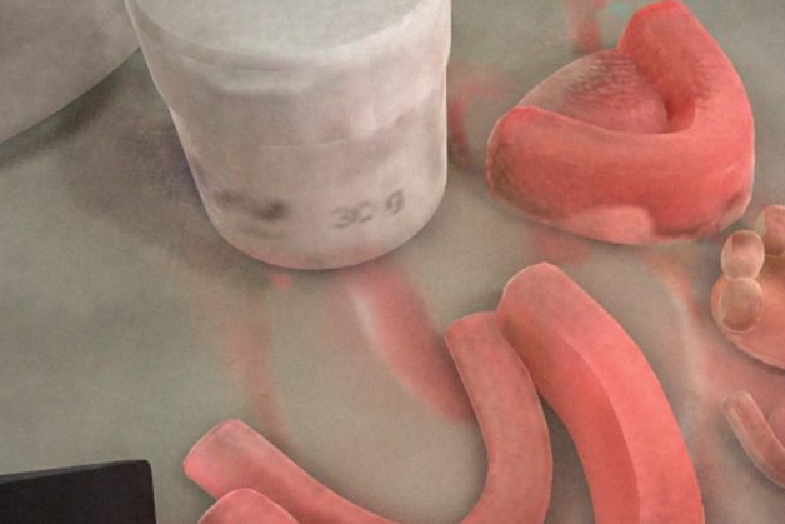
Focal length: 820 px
If the gripper moves 0.6 inches in the direction it points, is it still short of the white jar near (273, 195), or not? Answer: yes
Horizontal alignment with the white jar near (273, 195) requires moving which way, left or right? Answer: left
What is the projected distance from the fingertips to point (13, 70) along the approach direction (inches)? Answer: about 2.6 inches
How big is the gap between the gripper tips and point (320, 260) (inches)? Answer: about 2.1 inches
Give the two-axis move, ignoring depth, that centers the gripper on point (13, 70). Use inches. Answer: 3.6 inches to the left; 2.3 inches up
How far away is point (10, 80) from the hand's fingertips (inches)? Answer: about 4.9 inches
Determine, in the wrist camera frame, whether the TCP must shift up or down to point straight at the white jar near (273, 195). Answer: up
